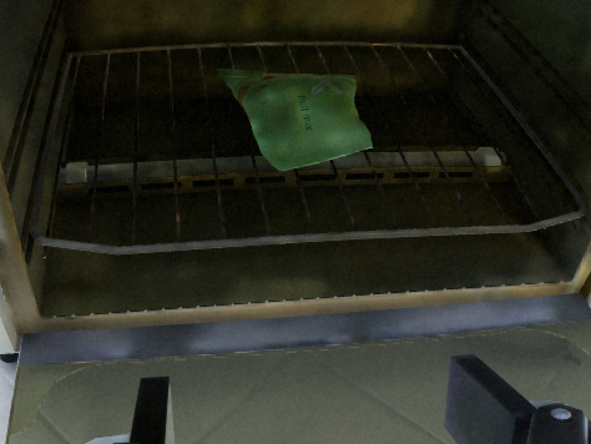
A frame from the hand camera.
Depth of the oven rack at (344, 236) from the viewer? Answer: About 265 millimeters.
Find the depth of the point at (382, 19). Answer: About 411 millimeters.
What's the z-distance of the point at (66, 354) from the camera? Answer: About 253 millimeters.
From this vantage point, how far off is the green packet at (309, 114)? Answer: About 298 millimeters.
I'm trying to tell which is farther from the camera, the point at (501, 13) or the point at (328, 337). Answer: The point at (501, 13).
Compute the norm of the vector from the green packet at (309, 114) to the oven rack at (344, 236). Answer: About 66 millimeters.
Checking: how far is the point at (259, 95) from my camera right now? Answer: About 310 millimeters.
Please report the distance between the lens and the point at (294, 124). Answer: About 294 millimeters.
